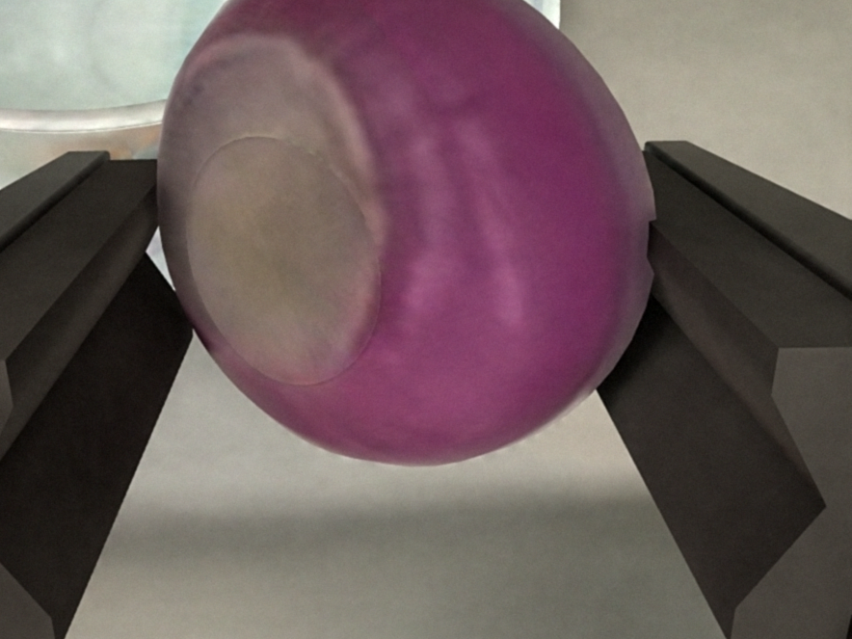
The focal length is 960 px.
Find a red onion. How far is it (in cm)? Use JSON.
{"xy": [399, 207], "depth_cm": 7.6}
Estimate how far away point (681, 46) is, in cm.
28.5
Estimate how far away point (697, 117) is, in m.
0.274
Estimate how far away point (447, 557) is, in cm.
23.0
